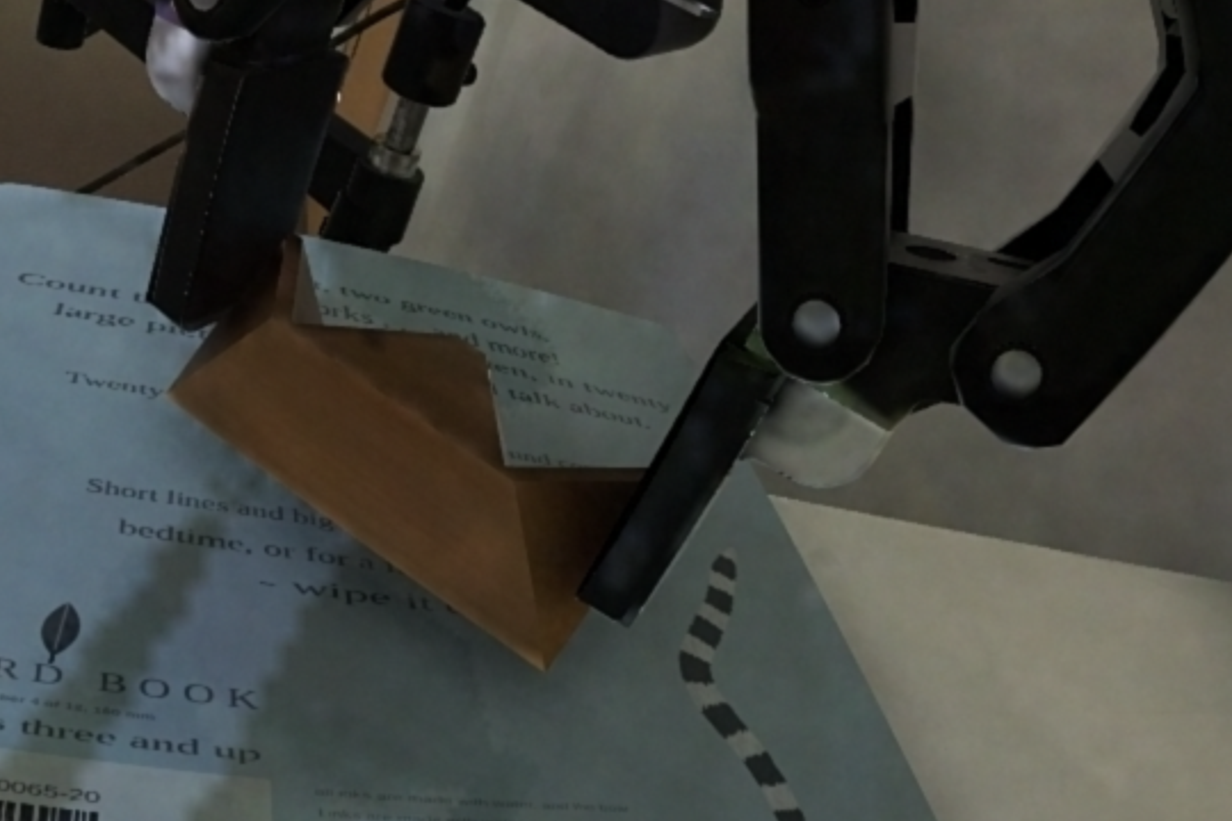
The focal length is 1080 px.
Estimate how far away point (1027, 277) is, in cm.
8.7
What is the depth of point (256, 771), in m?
0.115
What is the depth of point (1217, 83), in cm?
7.0
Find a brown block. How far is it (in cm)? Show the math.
Location: (368, 411)
Edge pixels: (353, 535), (483, 352)
Size in the image = √((483 − 353)² + (535 − 352)²) = 224 px
Physical size ≈ 2.9 cm
Depth = focal length × physical size / size in the image = 1080 × 2.9 / 224 = 14.0 cm
